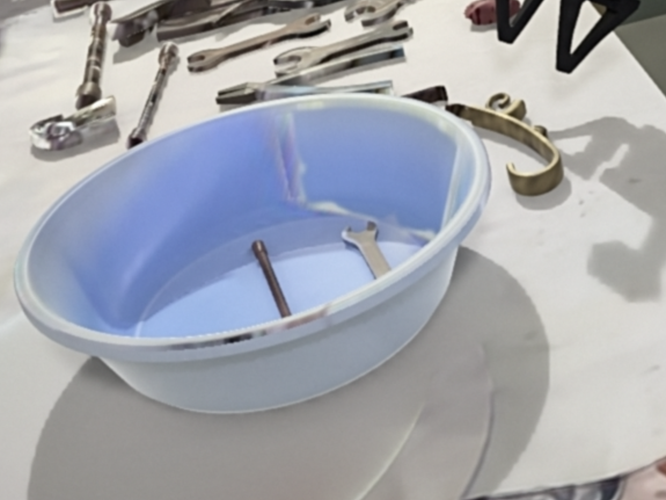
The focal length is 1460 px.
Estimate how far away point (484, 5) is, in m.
1.361
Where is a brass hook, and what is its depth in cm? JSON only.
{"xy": [553, 173], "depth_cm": 108.6}
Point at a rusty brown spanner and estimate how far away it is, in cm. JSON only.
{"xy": [300, 30], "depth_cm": 141.3}
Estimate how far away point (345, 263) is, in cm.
104.7
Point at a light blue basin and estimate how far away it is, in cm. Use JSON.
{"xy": [104, 274], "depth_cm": 103.0}
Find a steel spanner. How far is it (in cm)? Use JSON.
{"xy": [361, 43], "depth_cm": 136.3}
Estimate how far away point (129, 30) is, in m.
1.449
